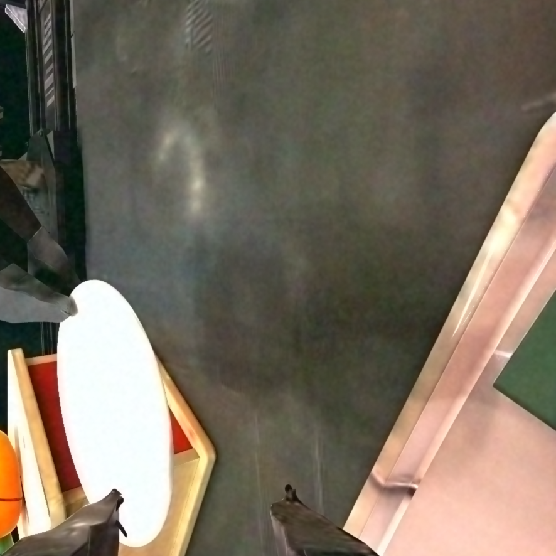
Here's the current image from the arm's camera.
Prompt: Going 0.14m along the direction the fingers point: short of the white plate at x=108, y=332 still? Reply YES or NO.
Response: NO.

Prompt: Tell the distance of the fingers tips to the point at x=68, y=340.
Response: Roughly 0.111m.

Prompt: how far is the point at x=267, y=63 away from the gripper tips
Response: About 0.210m.

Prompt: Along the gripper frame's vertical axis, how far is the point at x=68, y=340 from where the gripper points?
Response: 0.021m up.

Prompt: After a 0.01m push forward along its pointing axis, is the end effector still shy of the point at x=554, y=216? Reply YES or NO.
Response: YES.

